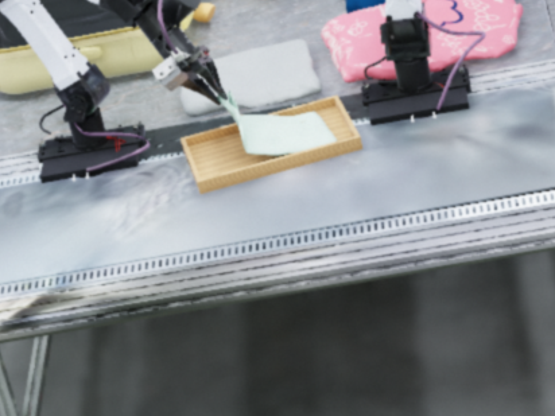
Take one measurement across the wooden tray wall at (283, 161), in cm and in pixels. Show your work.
Physical size ≈ 29.2 cm
Endpoints: (202, 184), (360, 140)
Size in pixels = √((360 − 202)² + (184 − 140)²) = 164 px
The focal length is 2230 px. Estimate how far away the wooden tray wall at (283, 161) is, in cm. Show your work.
Distance from the camera = focal length × physical size ÷ size in pixels = 2230 × 29.2 ÷ 164 = 397.0 cm
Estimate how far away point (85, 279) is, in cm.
379.0
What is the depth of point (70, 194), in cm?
402.5
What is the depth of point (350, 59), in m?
4.206
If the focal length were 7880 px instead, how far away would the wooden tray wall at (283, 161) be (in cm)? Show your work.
Distance from the camera = focal length × physical size ÷ size in pixels = 7880 × 29.2 ÷ 164 = 1403.0 cm
